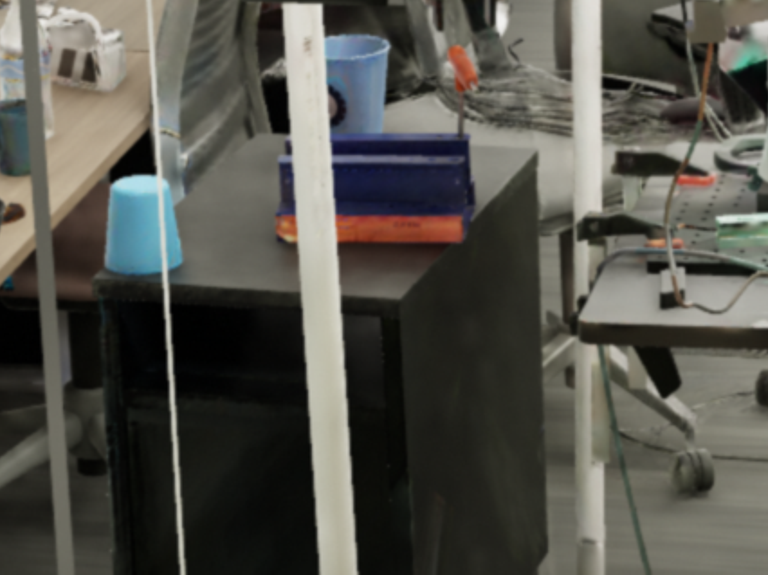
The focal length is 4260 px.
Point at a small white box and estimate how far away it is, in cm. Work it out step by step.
Position in the image: (80, 63)
Edge pixels: (82, 12), (82, 87)
Span in the image = 87 - 12 = 75 px
Real span: about 10.5 cm
Distance from the camera = focal length * real span / span in the image = 4260 * 10.5 / 75 = 596.4 cm
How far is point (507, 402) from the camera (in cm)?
450.7
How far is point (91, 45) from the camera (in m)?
5.70
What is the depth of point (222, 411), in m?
4.20
